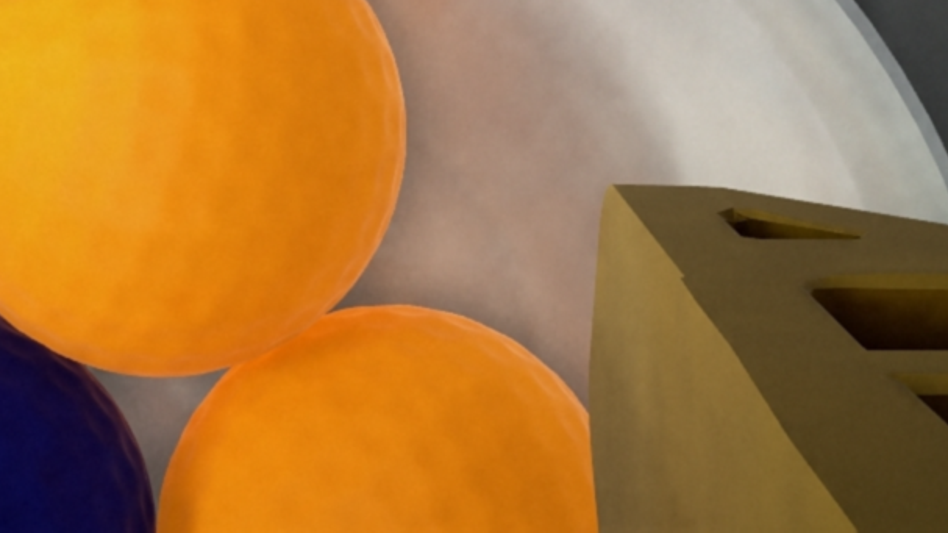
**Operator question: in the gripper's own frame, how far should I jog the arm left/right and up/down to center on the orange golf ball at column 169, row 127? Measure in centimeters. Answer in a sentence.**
The alignment correction needed for the orange golf ball at column 169, row 127 in the tool frame is 0.1 centimeters left and 1.5 centimeters down.

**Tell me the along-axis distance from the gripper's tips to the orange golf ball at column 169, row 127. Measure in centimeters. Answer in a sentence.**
The fingertips would draw level with the orange golf ball at column 169, row 127 after a forward move of 3.8 centimeters.

